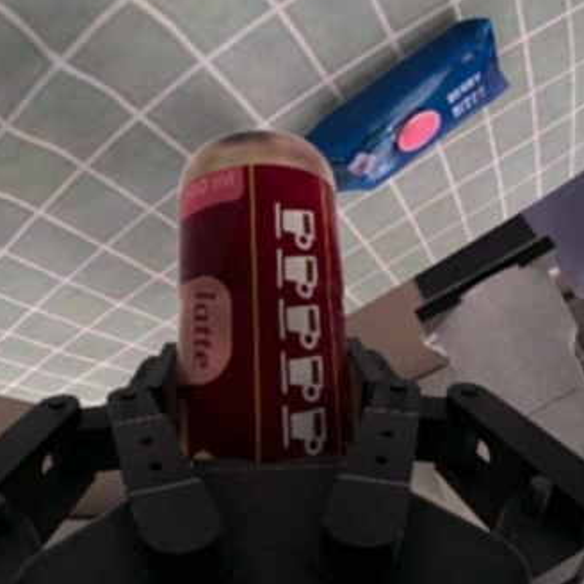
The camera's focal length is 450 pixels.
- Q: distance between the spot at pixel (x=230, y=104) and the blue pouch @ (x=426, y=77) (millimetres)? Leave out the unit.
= 90
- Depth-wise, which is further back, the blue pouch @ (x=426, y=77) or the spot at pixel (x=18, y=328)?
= spot at pixel (x=18, y=328)
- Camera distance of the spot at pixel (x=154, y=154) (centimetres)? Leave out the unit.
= 19.9
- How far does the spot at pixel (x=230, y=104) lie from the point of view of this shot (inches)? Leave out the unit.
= 7.5
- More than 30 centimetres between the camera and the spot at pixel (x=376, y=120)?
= No
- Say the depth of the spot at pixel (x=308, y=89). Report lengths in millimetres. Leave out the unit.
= 197
